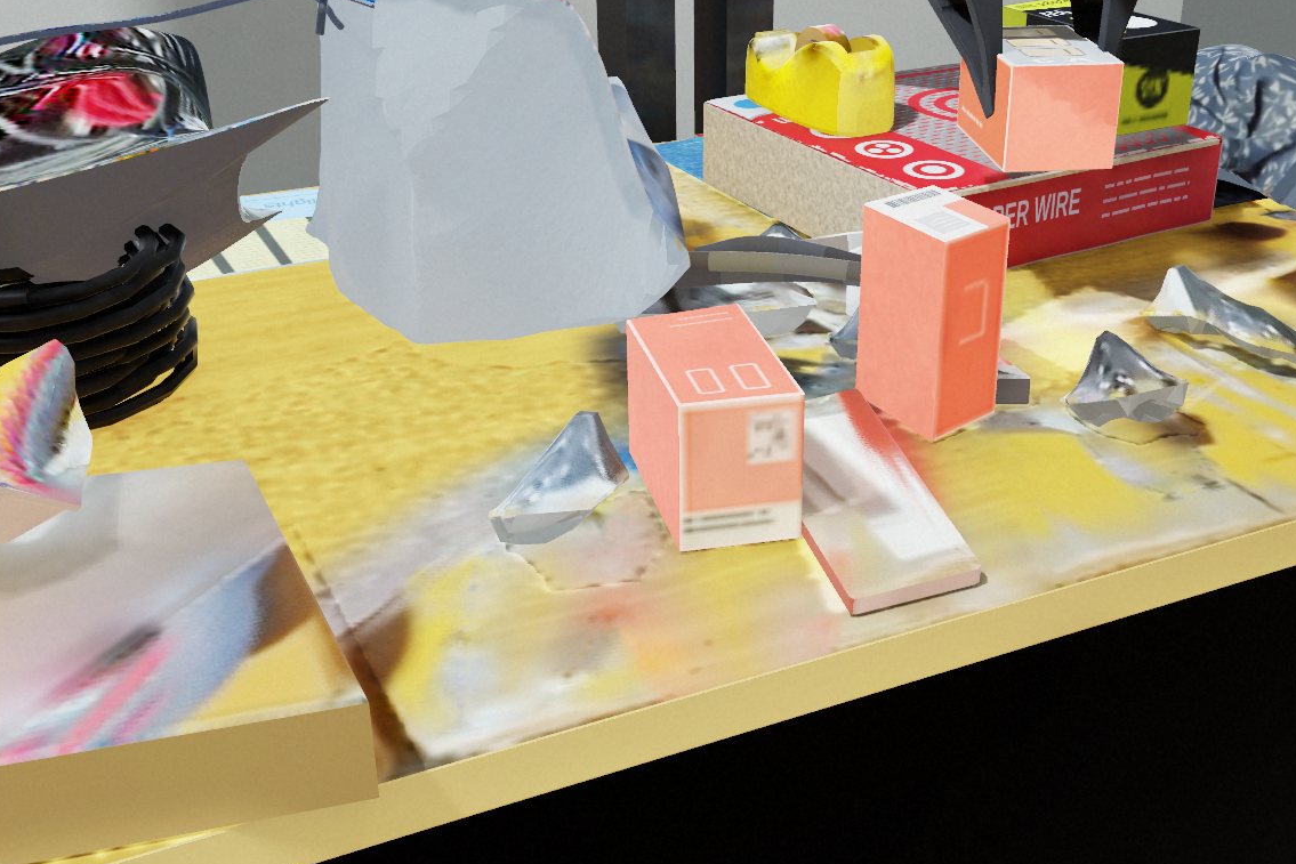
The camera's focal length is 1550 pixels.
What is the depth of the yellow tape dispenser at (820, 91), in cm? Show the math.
True size ≈ 6.6 cm
Endpoints: (820, 25), (820, 132)
Size in the image = 132 − 25 = 107 px
Depth = focal length × true size ÷ size in the image = 1550 × 6.6 ÷ 107 = 95.6 cm
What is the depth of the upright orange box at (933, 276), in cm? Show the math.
True size ≈ 11.1 cm
Endpoints: (926, 438), (938, 187)
Size in the image = √((938 − 926)² + (438 − 187)²) = 251 px
Depth = focal length × true size ÷ size in the image = 1550 × 11.1 ÷ 251 = 68.5 cm
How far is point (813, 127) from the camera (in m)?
0.895
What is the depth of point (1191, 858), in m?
0.678
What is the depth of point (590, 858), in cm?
52.5
